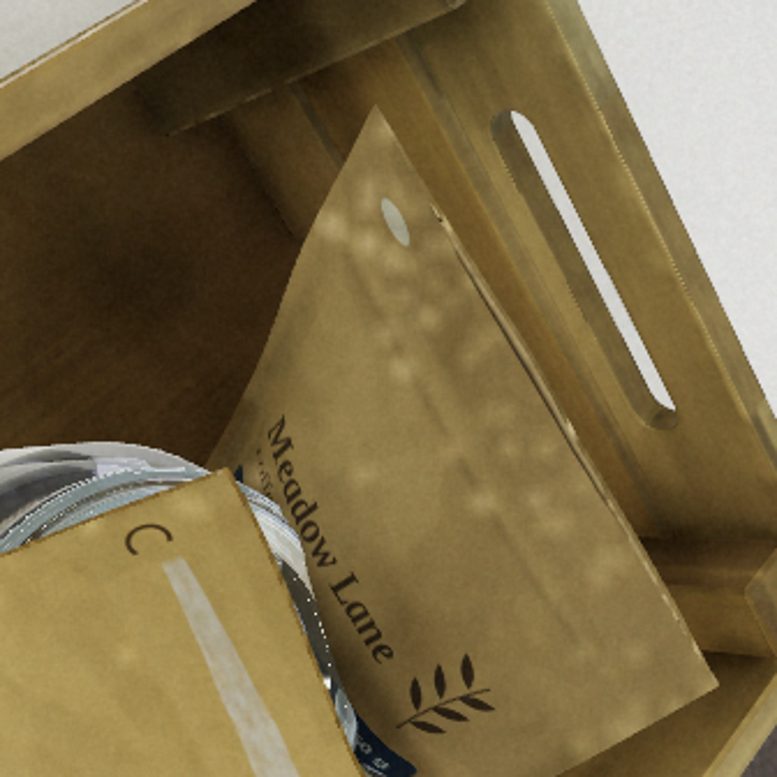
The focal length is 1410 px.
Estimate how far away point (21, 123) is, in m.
0.232
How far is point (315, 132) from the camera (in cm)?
38.2
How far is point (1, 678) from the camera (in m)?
0.240
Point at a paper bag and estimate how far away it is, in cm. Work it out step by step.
Position in the image: (408, 482)
Endpoints: (289, 278), (566, 769)
Apparent size = sqrt((566 - 289)**2 + (769 - 278)**2) = 564 px
True size ~ 11.9 cm
Distance = focal length * true size / apparent size = 1410 * 11.9 / 564 = 29.8 cm
